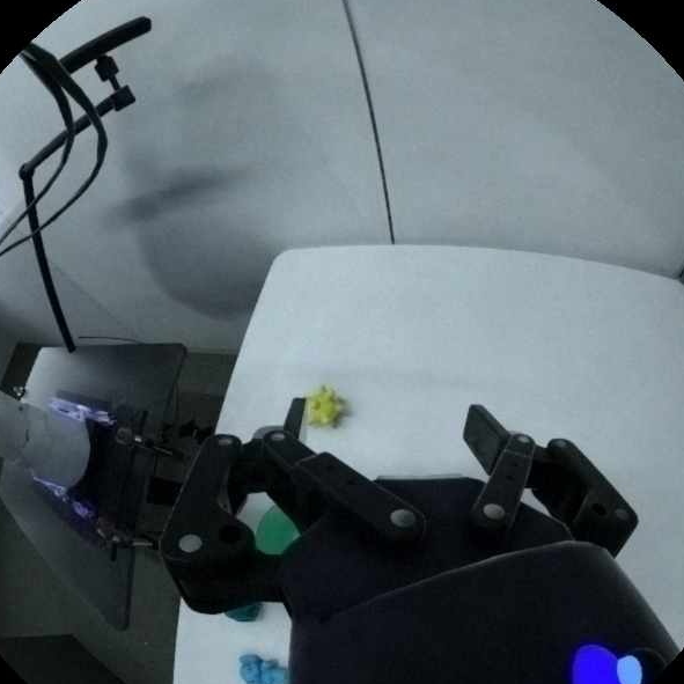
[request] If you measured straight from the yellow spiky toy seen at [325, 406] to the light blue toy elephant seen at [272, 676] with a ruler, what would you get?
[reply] The segment joining the yellow spiky toy seen at [325, 406] and the light blue toy elephant seen at [272, 676] has a length of 49.4 cm.
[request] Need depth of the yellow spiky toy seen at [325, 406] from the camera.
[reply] The estimated depth of the yellow spiky toy seen at [325, 406] from the camera is 48.9 cm.
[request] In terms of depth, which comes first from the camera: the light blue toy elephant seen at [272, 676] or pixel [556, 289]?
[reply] For the light blue toy elephant seen at [272, 676] versus pixel [556, 289], closer to the camera is the light blue toy elephant seen at [272, 676].
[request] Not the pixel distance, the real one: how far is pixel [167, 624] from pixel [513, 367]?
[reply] The estimated distance from pixel [513, 367] to pixel [167, 624] is 167.2 cm.
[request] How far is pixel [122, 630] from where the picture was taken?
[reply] The camera is separated from pixel [122, 630] by 26.8 cm.
